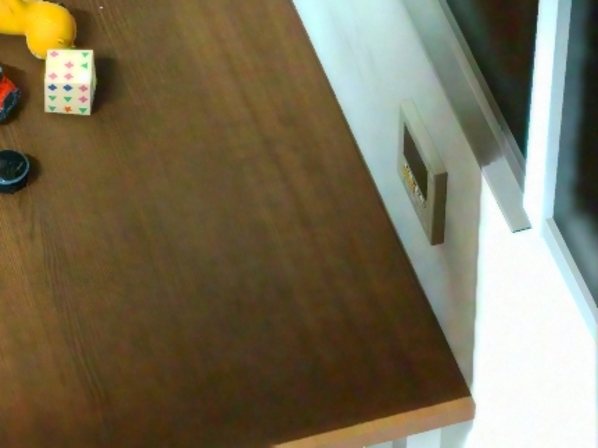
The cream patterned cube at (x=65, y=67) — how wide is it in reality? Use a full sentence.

The width of the cream patterned cube at (x=65, y=67) is 6 centimetres.

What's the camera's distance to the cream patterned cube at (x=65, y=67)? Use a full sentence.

In camera coordinates, the cream patterned cube at (x=65, y=67) has a depth of 451 centimetres.

